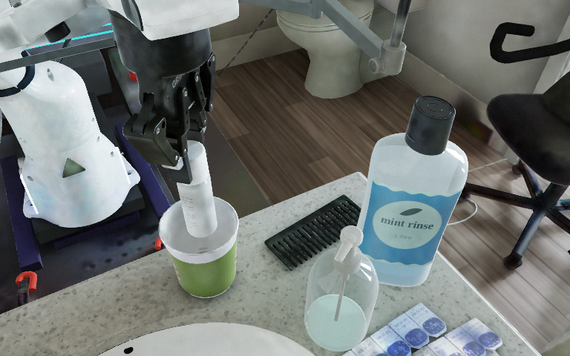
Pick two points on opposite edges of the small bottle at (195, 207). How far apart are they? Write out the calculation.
Physical span ~ 3.5 cm
Opposite edges: (182, 210), (214, 203)
Apparent span = sqrt((214 - 182)**2 + (210 - 203)**2) = 33 px
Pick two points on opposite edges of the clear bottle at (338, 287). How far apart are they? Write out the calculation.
Physical span ~ 7.5 cm
Opposite edges: (307, 284), (378, 292)
Apparent span = sqrt((378 - 307)**2 + (292 - 284)**2) = 71 px
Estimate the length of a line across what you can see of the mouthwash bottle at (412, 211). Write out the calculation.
Physical span ~ 9.6 cm
Opposite edges: (362, 201), (448, 219)
Apparent span = sqrt((448 - 362)**2 + (219 - 201)**2) = 88 px
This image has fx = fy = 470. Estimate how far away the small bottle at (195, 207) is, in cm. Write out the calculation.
Depth = focal length * physical span / apparent span = 470 * 3.5 / 33 = 49.8 cm
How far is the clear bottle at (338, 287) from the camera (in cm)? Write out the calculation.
Depth = focal length * physical span / apparent span = 470 * 7.5 / 71 = 49.6 cm
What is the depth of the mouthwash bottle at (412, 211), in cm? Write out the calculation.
Depth = focal length * physical span / apparent span = 470 * 9.6 / 88 = 51.3 cm
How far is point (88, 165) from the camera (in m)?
0.695
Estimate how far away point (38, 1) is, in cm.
32.9
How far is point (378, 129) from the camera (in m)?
2.342
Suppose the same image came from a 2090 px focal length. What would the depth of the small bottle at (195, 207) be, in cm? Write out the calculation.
Depth = focal length * physical span / apparent span = 2090 * 3.5 / 33 = 221.7 cm
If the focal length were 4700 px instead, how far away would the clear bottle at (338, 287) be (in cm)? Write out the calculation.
Depth = focal length * physical span / apparent span = 4700 * 7.5 / 71 = 496.5 cm
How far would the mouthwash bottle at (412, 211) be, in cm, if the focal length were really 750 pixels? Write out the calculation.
Depth = focal length * physical span / apparent span = 750 * 9.6 / 88 = 81.8 cm
